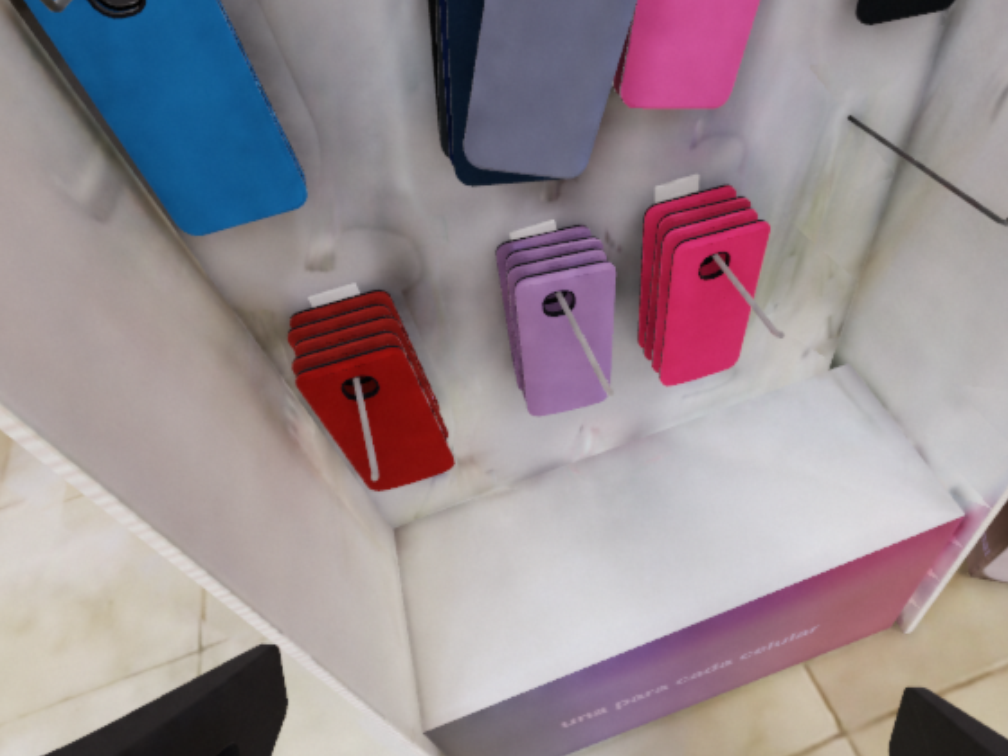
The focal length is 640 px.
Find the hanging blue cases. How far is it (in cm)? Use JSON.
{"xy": [229, 141], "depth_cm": 34.3}
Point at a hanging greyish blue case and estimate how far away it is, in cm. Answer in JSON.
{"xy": [569, 56], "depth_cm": 29.2}
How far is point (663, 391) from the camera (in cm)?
70.3
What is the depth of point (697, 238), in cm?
46.1
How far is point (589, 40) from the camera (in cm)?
28.8
